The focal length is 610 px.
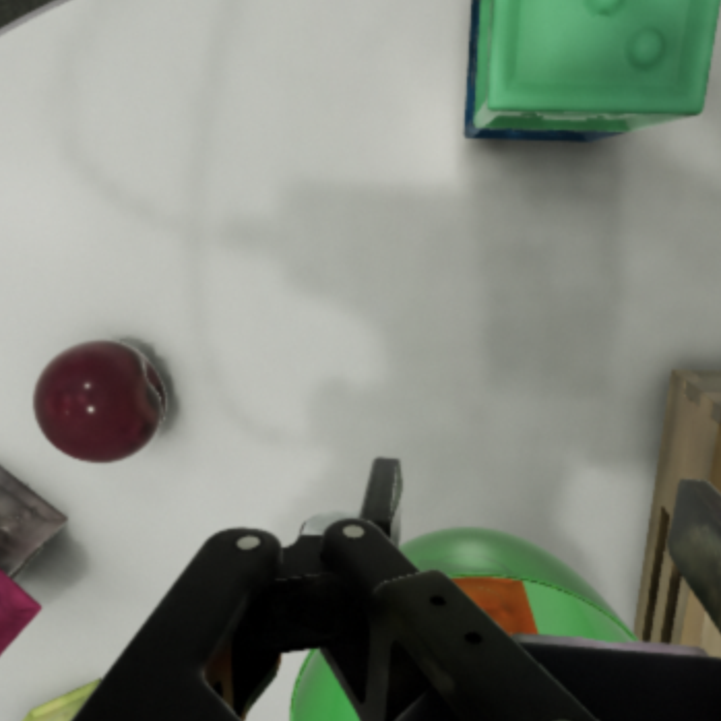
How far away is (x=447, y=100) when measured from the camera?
25.5cm

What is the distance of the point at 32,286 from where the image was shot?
11.73 inches

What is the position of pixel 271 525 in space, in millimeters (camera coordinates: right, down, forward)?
(-44, 87, 319)

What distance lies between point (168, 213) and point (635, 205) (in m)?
0.203

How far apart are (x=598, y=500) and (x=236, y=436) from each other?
0.597 ft

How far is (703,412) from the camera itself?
23.8 centimetres

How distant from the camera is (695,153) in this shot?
0.249 metres

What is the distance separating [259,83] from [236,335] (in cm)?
10.8

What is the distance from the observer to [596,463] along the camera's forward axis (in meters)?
0.289

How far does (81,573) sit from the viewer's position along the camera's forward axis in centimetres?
33.9

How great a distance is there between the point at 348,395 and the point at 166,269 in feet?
0.330

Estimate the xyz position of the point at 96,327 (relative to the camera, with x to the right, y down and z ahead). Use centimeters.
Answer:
(-12.2, -1.4, 30.0)

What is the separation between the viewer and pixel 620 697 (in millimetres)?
78

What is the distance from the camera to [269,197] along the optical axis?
10.80 inches

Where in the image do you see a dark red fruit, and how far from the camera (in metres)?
[114,393], 0.260 metres
